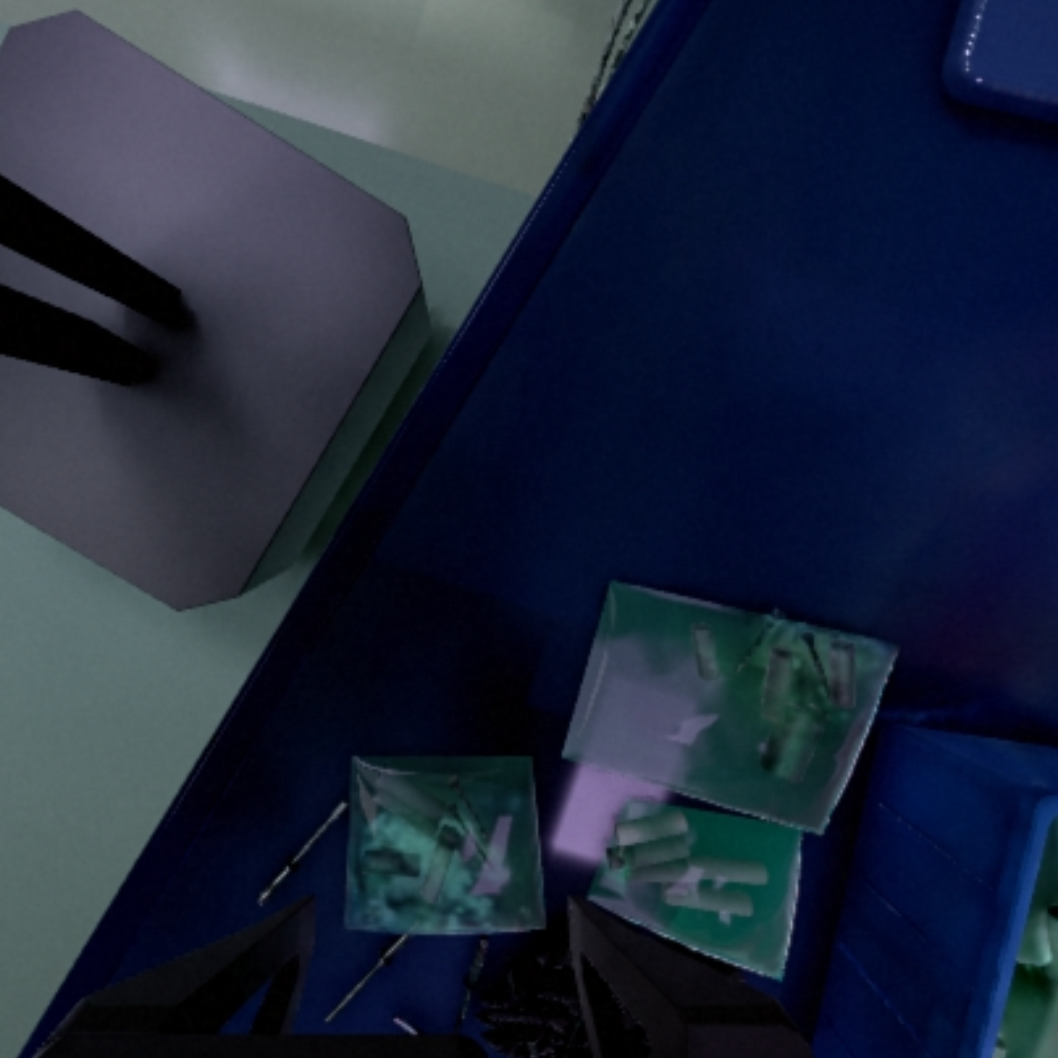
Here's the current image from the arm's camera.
Does the green bag at pixel (481, 870) measure wider than 3.6 cm across? Write 1 for yes and 0 for no.
=> 1
